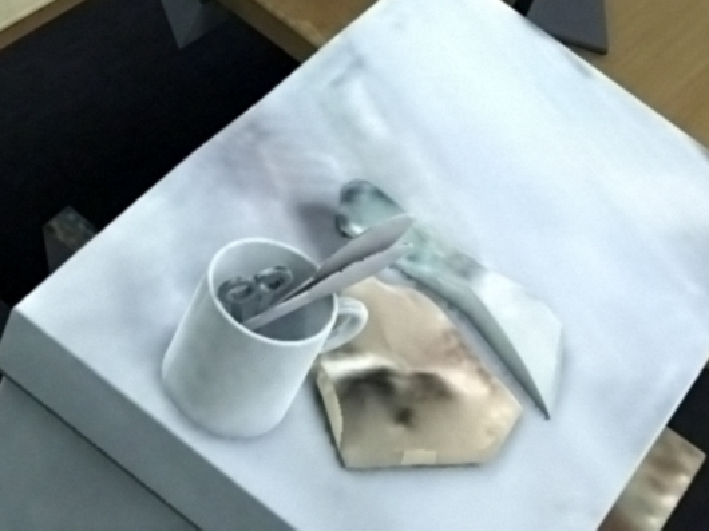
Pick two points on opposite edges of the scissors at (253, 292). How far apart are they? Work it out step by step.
True size ~ 3.4 cm
Opposite edges: (229, 303), (291, 275)
Size in pixels = sqrt((291 - 229)**2 + (303 - 275)**2) = 68 px
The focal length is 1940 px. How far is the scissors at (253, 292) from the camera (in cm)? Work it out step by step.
Distance = focal length * true size / size in pixels = 1940 * 3.4 / 68 = 97.0 cm
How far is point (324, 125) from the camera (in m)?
1.217
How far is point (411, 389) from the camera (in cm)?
105.7
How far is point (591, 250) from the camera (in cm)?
122.0
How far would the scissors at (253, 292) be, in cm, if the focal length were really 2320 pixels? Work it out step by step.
Distance = focal length * true size / size in pixels = 2320 * 3.4 / 68 = 116.0 cm
